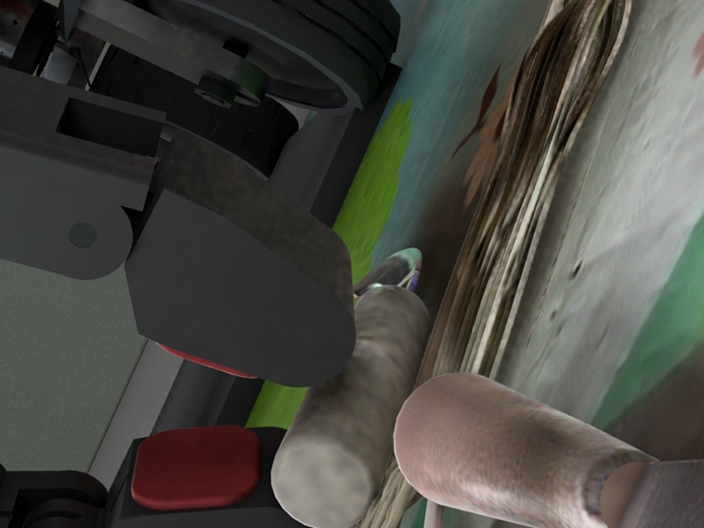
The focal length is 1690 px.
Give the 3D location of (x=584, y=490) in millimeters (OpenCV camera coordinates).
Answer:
(35, 34, 254)

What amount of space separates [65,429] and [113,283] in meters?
0.185

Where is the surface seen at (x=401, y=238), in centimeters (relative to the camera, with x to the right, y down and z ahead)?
(1.7, -0.9, 59.9)

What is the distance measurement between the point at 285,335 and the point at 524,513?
4.17 inches

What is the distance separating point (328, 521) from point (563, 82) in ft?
0.402

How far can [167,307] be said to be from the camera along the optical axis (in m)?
0.369

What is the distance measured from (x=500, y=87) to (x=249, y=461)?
18.9 centimetres

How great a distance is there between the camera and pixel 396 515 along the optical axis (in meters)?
0.360

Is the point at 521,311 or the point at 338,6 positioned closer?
the point at 521,311

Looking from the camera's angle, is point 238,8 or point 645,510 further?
point 238,8

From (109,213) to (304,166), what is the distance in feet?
1.815

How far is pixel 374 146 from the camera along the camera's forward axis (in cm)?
77.7

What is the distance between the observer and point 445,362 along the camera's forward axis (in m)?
0.406

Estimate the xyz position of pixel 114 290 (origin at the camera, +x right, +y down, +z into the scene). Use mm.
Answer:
(-289, 32, 2055)

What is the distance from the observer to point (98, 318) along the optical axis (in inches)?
80.68

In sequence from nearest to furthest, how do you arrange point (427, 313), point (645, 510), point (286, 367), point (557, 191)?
point (645, 510) < point (286, 367) < point (557, 191) < point (427, 313)

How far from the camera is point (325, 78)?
79.6 cm

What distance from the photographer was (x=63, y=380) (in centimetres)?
203.7

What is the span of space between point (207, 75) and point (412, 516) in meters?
0.412

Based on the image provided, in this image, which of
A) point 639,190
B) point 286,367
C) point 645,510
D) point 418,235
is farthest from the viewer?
point 418,235

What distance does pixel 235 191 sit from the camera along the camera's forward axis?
378 millimetres

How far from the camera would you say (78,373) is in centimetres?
204.1

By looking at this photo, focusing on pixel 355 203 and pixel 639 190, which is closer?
pixel 639 190
